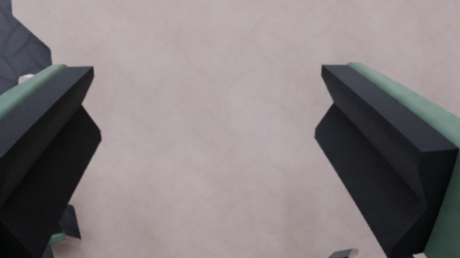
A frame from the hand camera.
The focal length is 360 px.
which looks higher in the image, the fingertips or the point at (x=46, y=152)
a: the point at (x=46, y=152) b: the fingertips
b
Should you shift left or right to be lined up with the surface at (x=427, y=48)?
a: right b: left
a
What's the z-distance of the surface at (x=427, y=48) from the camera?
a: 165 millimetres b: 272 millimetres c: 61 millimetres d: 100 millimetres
a
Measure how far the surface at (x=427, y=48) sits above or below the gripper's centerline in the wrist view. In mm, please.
2 millimetres up
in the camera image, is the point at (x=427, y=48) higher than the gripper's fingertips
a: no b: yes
b
